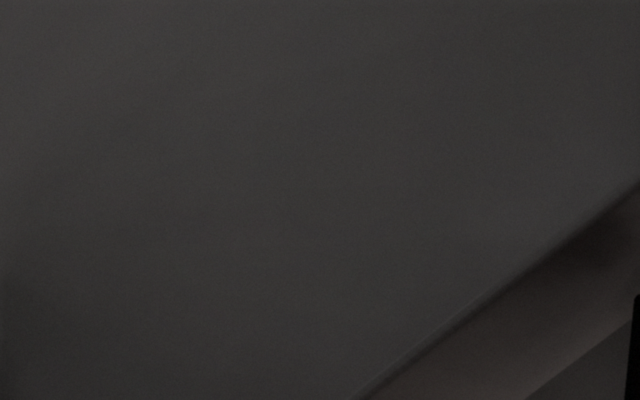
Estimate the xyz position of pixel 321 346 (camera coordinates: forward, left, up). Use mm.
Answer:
(59, 0, -13)

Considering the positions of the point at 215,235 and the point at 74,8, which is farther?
the point at 74,8

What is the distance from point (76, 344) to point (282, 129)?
0.033 metres

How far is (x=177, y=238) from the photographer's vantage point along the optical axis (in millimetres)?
71

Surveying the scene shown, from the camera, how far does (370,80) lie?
67mm

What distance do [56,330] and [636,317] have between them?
0.063 m

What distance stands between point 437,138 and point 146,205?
0.034 m

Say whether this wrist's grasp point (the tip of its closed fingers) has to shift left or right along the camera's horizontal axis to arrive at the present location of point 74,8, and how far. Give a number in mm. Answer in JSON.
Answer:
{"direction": "left", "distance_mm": 28}

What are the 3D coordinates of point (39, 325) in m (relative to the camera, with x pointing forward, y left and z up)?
(0.075, 0.032, -0.014)

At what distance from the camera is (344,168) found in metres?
0.065

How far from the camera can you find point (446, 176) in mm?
60

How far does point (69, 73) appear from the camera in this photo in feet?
0.293

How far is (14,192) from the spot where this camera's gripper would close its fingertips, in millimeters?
39

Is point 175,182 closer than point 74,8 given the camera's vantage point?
Yes

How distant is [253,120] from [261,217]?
0.039ft

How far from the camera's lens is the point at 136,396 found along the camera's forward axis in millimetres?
66

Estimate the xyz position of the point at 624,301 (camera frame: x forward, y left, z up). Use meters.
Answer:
(0.078, -0.037, -0.012)

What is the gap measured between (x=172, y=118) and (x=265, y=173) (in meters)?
0.016

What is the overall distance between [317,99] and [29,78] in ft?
0.156

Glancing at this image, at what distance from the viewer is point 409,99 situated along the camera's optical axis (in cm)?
6.4

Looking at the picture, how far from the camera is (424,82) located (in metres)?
0.064

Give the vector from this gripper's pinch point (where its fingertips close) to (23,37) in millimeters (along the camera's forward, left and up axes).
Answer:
(14, 36, 45)

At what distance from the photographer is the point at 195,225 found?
7.0 cm

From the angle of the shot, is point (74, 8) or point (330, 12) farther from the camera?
point (74, 8)
